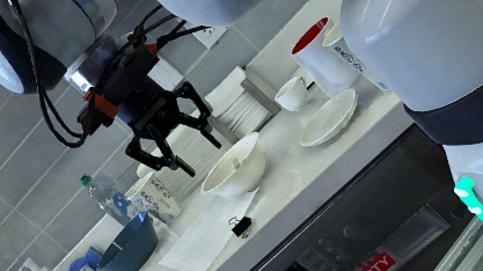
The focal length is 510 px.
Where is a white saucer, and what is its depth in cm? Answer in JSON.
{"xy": [337, 108], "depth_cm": 82.9}
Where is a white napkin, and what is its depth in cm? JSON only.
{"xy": [204, 242], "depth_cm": 91.3}
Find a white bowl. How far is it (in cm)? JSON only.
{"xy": [244, 152], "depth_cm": 100.0}
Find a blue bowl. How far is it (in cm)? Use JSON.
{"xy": [132, 257], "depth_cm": 111.9}
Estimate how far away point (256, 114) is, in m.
1.150
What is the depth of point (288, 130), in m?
0.992
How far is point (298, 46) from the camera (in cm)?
93.6
